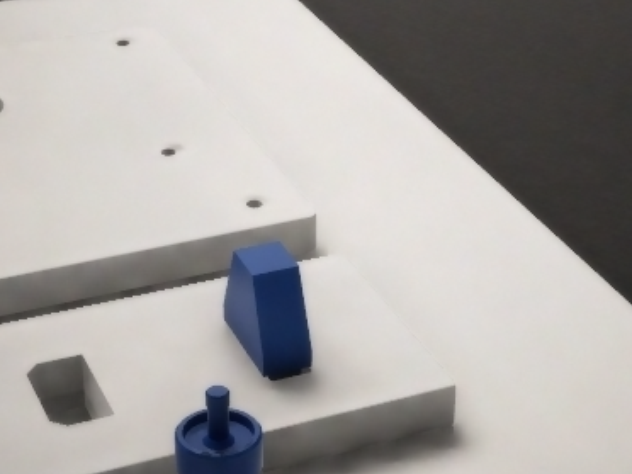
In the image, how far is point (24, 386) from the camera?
0.969 ft

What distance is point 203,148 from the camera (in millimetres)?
375

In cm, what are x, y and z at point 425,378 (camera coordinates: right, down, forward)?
(1.9, 2.5, 29.8)

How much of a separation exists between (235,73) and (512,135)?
0.071 m

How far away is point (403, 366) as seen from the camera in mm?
301

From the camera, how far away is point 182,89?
401 millimetres

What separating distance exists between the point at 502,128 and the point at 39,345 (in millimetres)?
154

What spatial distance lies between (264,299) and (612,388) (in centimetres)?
6.7

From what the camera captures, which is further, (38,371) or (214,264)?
(214,264)

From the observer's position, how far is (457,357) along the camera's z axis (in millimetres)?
319

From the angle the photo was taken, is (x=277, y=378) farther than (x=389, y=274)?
No

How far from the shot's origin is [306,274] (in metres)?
0.328

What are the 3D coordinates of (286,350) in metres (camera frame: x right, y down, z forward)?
(-0.005, 0.020, 0.297)

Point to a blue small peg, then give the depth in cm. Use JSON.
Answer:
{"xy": [272, 306], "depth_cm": 29.5}

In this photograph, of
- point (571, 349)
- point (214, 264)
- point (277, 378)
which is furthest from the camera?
point (214, 264)

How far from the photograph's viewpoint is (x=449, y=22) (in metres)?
0.476

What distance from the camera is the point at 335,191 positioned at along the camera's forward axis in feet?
1.232

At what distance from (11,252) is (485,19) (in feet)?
0.624
